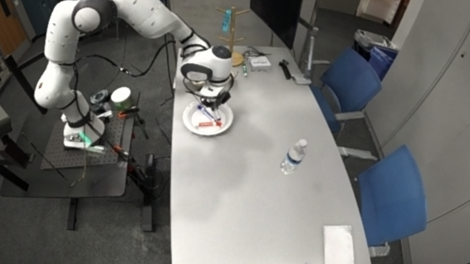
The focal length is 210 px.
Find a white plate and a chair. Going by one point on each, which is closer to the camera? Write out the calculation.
White plate: at (226, 112), depth ≈ 96.8 cm
Chair: at (399, 194), depth ≈ 73.0 cm
Compare the depths: 73.0 < 96.8
Answer: chair
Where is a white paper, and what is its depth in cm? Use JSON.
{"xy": [336, 254], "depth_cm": 63.8}
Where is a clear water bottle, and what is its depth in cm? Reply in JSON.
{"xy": [290, 158], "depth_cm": 72.1}
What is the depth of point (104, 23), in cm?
40.8
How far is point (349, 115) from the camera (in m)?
1.114
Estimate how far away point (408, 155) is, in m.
0.721
